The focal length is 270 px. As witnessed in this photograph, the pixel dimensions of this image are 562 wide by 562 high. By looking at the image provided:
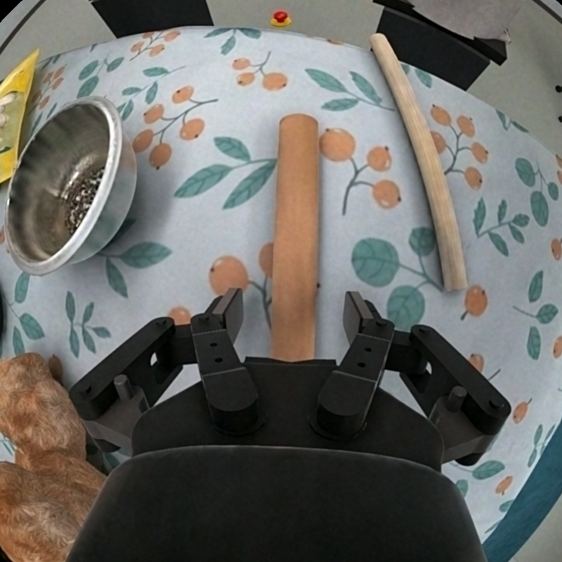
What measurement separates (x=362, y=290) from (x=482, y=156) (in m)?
0.168

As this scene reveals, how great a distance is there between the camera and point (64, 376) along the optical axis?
0.622 ft

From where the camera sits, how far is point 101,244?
158 mm

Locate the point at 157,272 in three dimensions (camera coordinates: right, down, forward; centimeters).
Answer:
(-9.0, -0.7, 18.5)

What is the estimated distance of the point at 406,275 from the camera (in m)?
0.176

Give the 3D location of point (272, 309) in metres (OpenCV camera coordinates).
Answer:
(-0.005, 0.017, 0.161)

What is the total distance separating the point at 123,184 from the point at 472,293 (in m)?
0.260

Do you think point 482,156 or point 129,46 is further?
point 129,46

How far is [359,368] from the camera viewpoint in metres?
0.072

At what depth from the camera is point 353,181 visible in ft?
0.587

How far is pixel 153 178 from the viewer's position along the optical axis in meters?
0.187

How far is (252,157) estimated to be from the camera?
0.183 metres

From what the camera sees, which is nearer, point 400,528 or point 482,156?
point 400,528

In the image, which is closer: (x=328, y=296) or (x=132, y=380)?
(x=132, y=380)

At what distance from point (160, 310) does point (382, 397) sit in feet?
0.543

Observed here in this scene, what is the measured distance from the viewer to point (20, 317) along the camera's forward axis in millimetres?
194

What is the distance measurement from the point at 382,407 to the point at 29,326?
1.039 ft
